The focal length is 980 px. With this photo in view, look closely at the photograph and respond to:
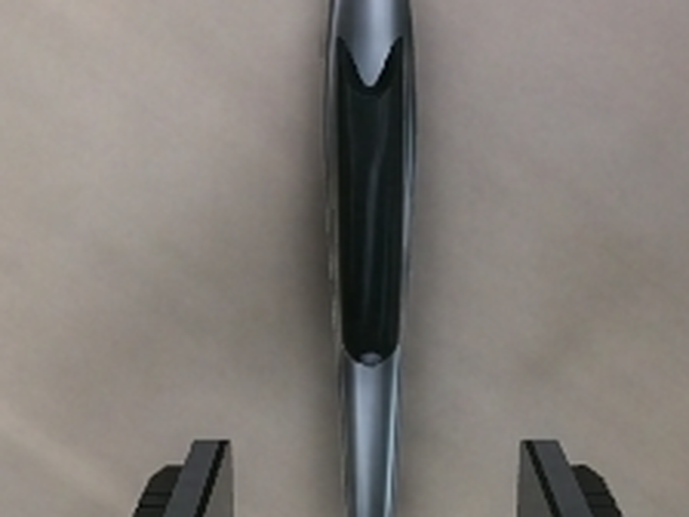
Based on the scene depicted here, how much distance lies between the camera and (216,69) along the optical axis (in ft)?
0.709

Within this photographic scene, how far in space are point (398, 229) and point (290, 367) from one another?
0.048 m

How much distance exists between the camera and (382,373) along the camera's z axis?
224 mm

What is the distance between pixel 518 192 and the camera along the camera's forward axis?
223 mm

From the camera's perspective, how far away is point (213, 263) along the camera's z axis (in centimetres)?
22.8

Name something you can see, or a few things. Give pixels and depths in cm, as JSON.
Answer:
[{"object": "ladle", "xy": [361, 303], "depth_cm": 21.1}]

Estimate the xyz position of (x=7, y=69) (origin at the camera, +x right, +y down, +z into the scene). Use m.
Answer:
(-0.074, -0.042, 0.217)

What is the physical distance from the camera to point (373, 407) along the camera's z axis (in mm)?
226

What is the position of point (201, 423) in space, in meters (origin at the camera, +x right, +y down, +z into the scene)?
(-0.034, 0.039, 0.239)

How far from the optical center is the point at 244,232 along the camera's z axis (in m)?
0.226

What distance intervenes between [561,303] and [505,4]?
70 millimetres

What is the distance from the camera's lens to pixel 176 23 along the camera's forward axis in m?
0.213

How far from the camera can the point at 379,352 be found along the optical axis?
0.217 meters

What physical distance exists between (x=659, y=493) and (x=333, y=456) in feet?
0.264
